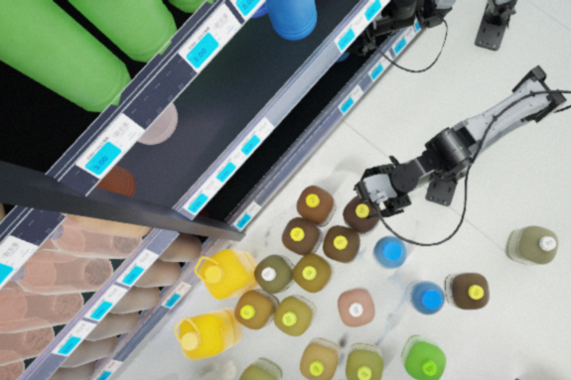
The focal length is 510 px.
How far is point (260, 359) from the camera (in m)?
1.329
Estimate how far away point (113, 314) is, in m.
1.187
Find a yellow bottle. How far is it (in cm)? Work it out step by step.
Pixel: (220, 327)
Opposite edges: (204, 313), (214, 356)
Apparent span = sqrt((214 - 204)^2 + (356 - 313)^2) = 44 px
Actual span: about 9.9 cm
Depth = focal length * actual span / apparent span = 510 * 9.9 / 44 = 114.8 cm
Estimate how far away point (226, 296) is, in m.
1.196
